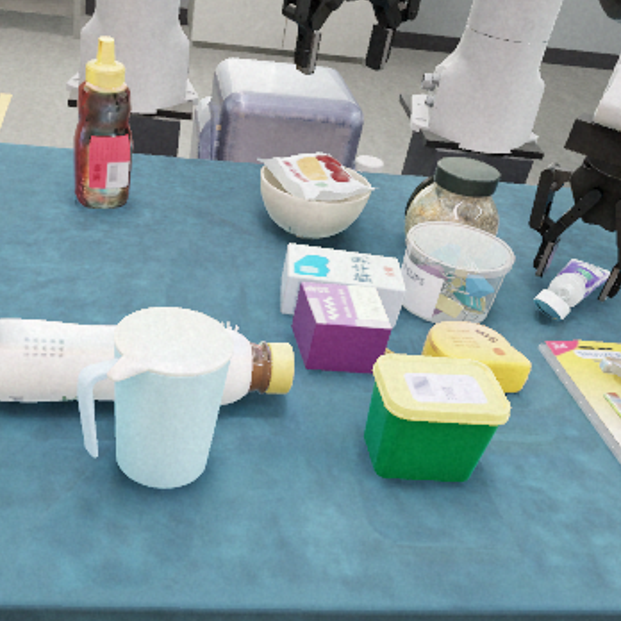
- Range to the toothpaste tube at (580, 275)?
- About 86.8 centimeters.
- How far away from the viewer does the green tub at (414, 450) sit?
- About 58.2 centimeters.
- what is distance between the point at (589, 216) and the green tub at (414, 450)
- About 37.8 centimeters.
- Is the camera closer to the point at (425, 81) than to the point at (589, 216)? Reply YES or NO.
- NO.
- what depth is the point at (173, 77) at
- About 118.1 centimeters.
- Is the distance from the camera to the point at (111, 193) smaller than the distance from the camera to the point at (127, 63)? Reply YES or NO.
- YES.
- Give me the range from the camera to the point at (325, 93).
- About 127.4 centimeters.
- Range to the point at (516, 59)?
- About 120.8 centimeters.
